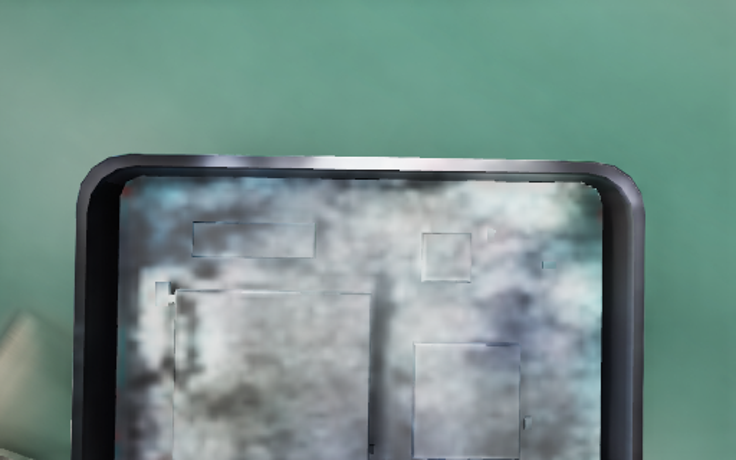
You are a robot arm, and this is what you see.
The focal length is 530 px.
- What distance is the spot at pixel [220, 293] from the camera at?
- 73 mm
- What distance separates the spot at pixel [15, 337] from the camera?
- 126 mm
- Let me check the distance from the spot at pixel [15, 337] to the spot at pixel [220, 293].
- 84 mm
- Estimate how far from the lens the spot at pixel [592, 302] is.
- 75 mm
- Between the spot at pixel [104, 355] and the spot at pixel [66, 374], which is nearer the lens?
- the spot at pixel [104, 355]
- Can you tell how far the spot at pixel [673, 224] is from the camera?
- 124 mm
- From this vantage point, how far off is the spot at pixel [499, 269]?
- 75 mm
